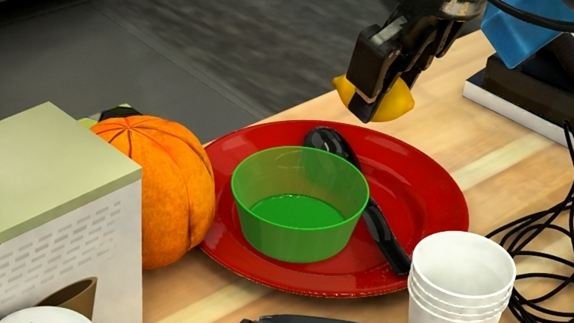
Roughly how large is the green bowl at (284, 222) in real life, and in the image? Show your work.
Real size ≈ 11.5 cm
Edge pixels: (236, 204), (366, 204)
Size in pixels = 366 − 236 = 130 px
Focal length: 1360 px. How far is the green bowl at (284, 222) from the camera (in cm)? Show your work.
Distance from the camera = focal length × real size / size in pixels = 1360 × 11.5 / 130 = 120.3 cm
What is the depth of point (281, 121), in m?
1.295
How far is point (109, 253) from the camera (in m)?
1.005
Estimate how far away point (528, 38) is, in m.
0.941
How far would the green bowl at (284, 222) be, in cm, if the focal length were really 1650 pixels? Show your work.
Distance from the camera = focal length × real size / size in pixels = 1650 × 11.5 / 130 = 146.0 cm
